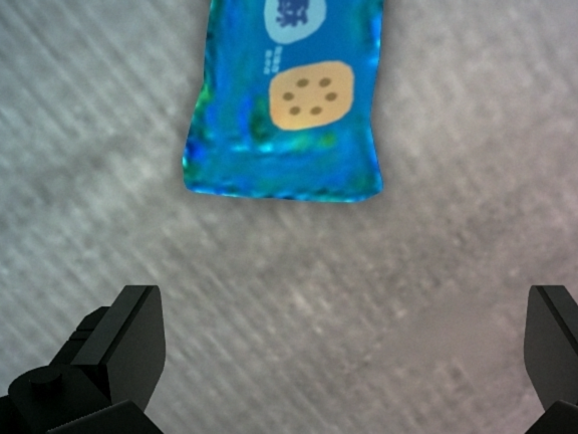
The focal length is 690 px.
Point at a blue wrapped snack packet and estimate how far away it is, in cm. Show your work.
Location: (308, 91)
Endpoints: (197, 100), (372, 101)
Apparent span = √((372 - 197)² + (101 - 100)²) = 175 px
Real span ≈ 6.4 cm
Distance = focal length × real span / apparent span = 690 × 6.4 / 175 = 25.2 cm
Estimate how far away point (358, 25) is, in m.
0.242
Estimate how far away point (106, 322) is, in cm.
14.0
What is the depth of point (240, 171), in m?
0.257
